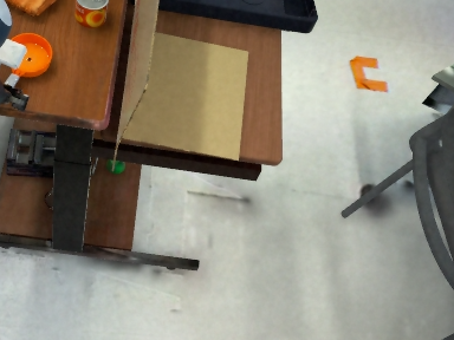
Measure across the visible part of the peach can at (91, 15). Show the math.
Physical size ~ 6.2 cm
Edges: (75, 13), (106, 17)
Size in pixels = sqrt((106 - 75)**2 + (17 - 13)**2) = 31 px
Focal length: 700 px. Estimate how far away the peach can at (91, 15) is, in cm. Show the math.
Depth = focal length * physical size / size in pixels = 700 * 6.2 / 31 = 140.0 cm
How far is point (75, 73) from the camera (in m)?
1.380
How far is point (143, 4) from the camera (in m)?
1.444
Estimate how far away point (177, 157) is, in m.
1.500
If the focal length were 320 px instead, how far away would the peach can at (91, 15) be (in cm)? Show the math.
Depth = focal length * physical size / size in pixels = 320 * 6.2 / 31 = 64.0 cm
